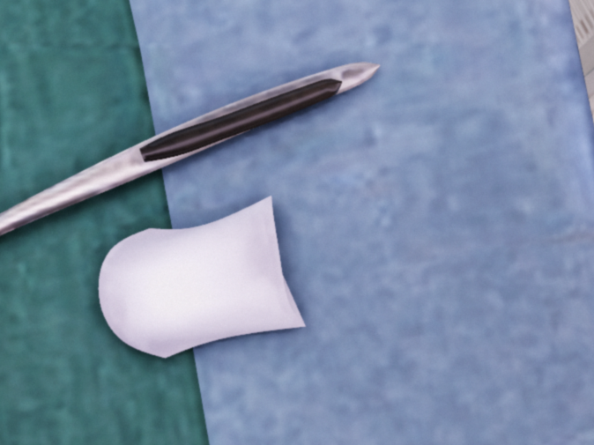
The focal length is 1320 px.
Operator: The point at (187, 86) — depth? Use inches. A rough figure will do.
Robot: 25 in
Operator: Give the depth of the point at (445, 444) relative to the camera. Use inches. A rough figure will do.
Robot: 25 in
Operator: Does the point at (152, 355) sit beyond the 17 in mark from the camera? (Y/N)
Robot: Y
